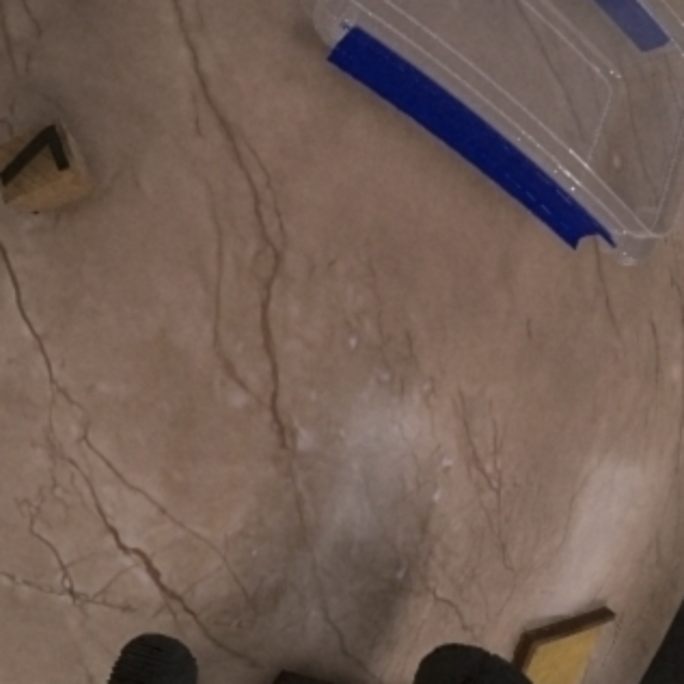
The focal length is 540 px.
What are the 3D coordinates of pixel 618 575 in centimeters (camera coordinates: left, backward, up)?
(-20.6, -34.0, -17.5)

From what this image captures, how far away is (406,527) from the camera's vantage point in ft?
0.867

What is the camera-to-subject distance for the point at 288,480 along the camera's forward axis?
0.780 feet

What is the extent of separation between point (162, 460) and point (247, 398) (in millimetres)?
46

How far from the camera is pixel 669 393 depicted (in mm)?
326

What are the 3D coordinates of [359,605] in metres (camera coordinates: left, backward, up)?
(-0.011, -0.263, -0.140)

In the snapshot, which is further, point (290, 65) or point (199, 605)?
point (199, 605)

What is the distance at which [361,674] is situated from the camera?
273 mm

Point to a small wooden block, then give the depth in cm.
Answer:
[50, 180], 14.1 cm

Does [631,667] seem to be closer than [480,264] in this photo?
No

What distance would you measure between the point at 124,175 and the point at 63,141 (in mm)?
54

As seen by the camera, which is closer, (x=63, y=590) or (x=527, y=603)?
(x=63, y=590)

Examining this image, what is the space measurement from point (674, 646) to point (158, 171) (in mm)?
695

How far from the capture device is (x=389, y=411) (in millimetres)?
250

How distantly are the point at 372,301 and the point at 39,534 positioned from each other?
0.603ft

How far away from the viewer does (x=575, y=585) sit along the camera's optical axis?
0.323 m

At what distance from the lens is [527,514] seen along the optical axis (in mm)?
293

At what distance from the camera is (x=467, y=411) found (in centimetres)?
26.5
